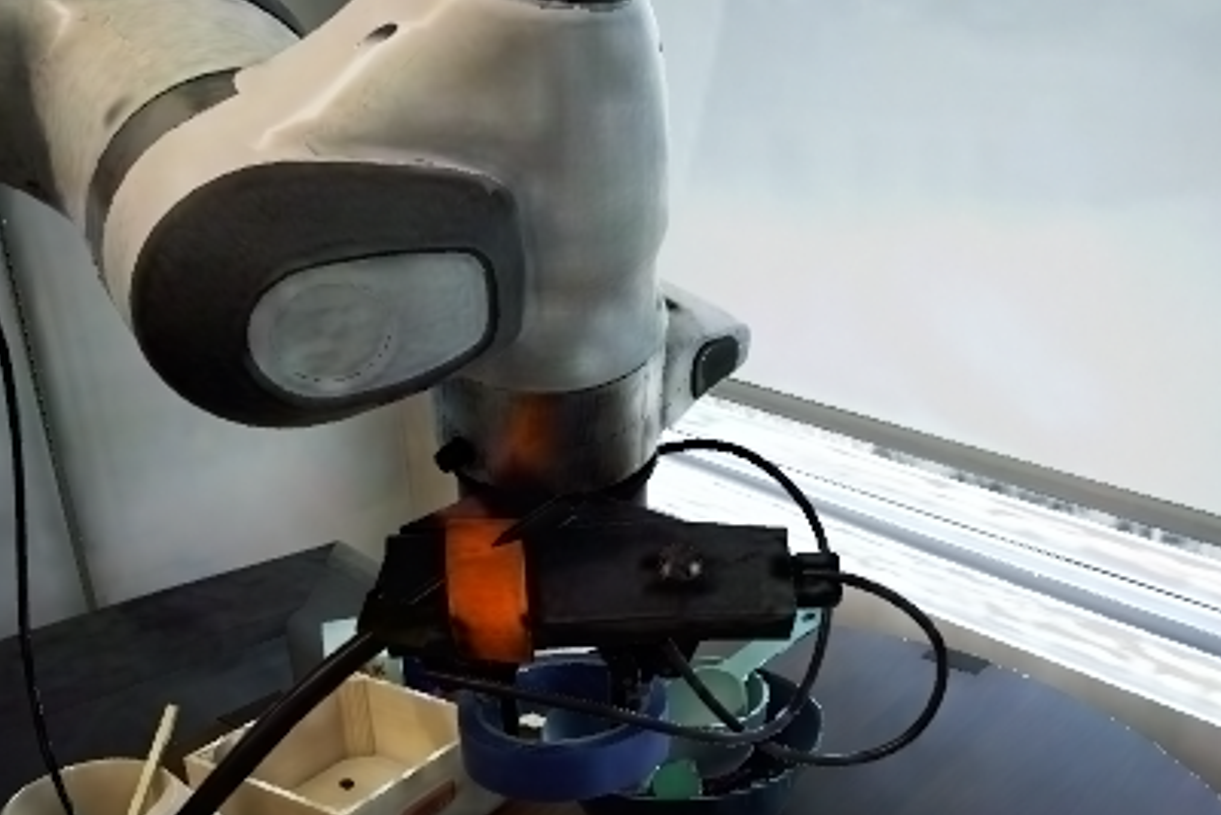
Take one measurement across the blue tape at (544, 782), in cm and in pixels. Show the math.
Physical span: about 8.4 cm
Edge pixels: (461, 737), (645, 778)
Apparent span = sqrt((645 - 461)^2 + (778 - 737)^2) = 189 px
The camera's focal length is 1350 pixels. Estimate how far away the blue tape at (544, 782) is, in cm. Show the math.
Depth = focal length * physical span / apparent span = 1350 * 8.4 / 189 = 60.0 cm
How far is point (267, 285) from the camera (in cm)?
35.9
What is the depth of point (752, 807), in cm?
78.8
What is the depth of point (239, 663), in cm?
180.6
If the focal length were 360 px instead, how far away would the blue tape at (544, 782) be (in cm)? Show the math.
Depth = focal length * physical span / apparent span = 360 * 8.4 / 189 = 16.0 cm
